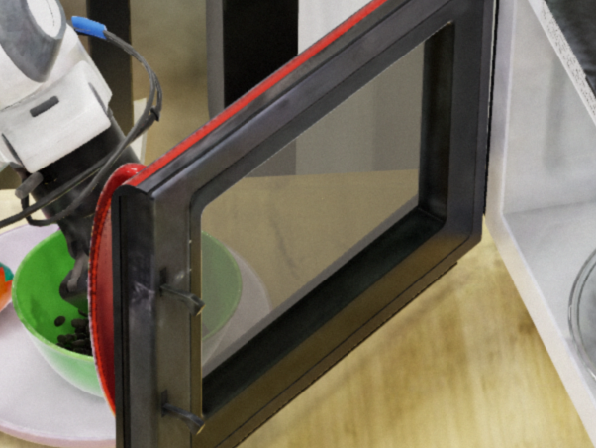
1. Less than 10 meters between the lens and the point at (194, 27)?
Yes
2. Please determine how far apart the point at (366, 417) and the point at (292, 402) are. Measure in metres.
0.05 meters
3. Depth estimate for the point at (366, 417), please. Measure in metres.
2.82 meters
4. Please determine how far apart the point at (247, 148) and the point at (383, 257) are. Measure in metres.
0.26 meters
